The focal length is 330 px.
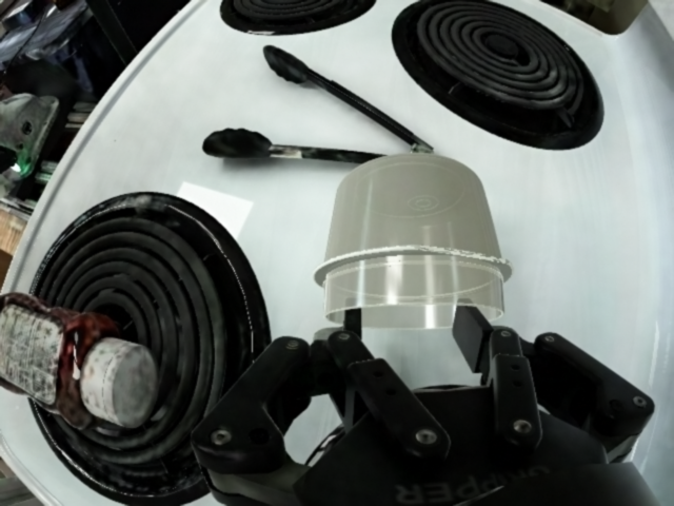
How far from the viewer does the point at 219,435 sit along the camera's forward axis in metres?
0.070

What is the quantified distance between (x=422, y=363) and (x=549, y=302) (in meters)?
0.103

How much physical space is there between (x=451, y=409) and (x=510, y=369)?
2.3 cm

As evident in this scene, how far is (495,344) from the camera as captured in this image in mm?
111

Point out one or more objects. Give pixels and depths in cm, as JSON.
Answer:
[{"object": "black kitchen utensil", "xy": [260, 144], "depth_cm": 21.7}, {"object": "burner", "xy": [486, 64], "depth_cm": 25.9}, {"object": "translucent tub", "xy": [402, 213], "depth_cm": 12.3}, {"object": "sauce bottle", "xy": [46, 362], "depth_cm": 14.3}]

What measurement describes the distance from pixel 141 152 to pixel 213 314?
0.166 metres

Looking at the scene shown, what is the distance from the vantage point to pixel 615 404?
6.8cm

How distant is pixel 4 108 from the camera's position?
325mm

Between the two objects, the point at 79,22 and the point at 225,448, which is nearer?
the point at 225,448

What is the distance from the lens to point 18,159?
37.3cm

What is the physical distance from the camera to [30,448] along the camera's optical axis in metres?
0.170

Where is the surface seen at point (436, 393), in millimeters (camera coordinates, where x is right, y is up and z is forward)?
(30, -42, 91)

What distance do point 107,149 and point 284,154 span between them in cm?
18.5

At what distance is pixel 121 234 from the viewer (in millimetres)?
219

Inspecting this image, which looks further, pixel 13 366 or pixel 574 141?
pixel 574 141

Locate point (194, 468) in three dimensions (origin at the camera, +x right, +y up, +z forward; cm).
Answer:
(-9.8, -14.8, 18.2)

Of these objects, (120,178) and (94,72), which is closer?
(120,178)

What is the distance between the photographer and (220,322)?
7.85 inches
